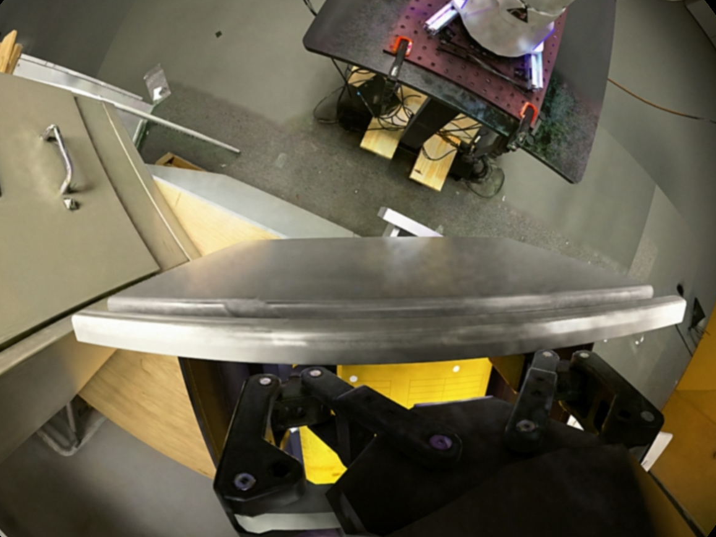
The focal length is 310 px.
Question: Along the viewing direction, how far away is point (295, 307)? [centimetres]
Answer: 14.9 cm

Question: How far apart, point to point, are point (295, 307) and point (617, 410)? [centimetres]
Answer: 14.6 cm

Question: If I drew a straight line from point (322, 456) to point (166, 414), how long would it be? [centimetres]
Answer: 43.0 cm

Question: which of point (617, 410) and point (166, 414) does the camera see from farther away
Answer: point (166, 414)

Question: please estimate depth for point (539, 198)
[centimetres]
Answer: 129.9 cm

